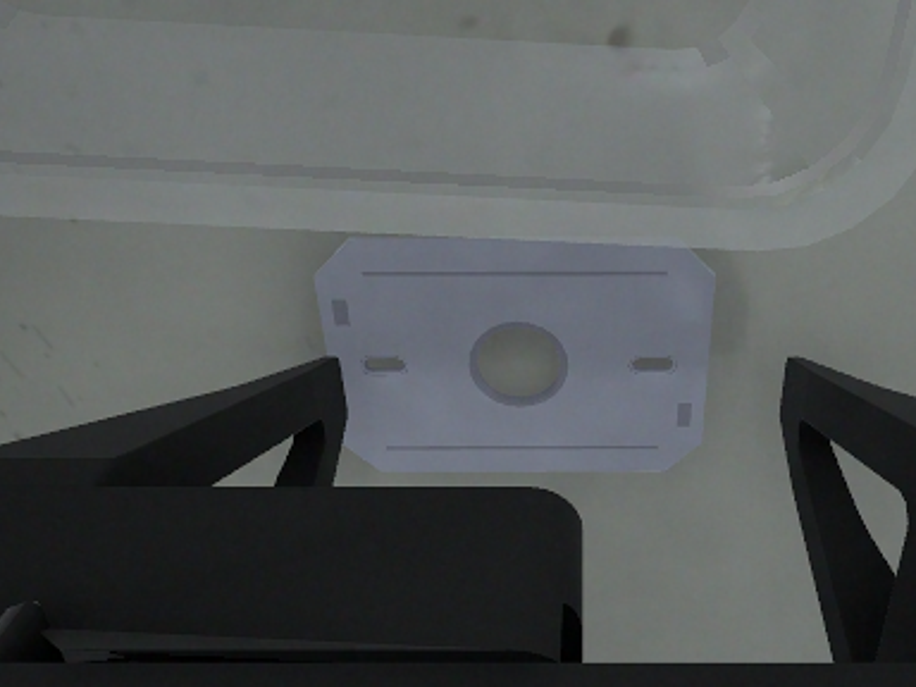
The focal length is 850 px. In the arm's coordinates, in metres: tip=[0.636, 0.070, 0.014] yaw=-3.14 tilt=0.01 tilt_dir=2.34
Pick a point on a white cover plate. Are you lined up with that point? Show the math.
White cover plate: at (609, 316)
Where the gripper would land: (564, 353)
Gap right in the picture ≈ 0.009 m
Gap up in the picture ≈ 0.009 m
Picture right, in the arm's axes = (cos(yaw), sin(yaw)) = (cos(-3.14), sin(-3.14)) = (-1.000, -0.002)
Picture up, in the arm's axes = (-sin(yaw), cos(yaw)) = (0.002, -1.000)
Move = gap right × picture right + gap up × picture up = 0.009 × (-1.000, -0.002) + 0.009 × (0.002, -1.000) = (-0.009, -0.009) m
Goal = tip + move = (0.636, 0.070) + (-0.009, -0.009) = (0.627, 0.061) m
Length of the move = √((-0.009)² + (-0.009)²) = 0.013 m
Lined up (within 0.02 m)? 0.013 < 0.02, so yes
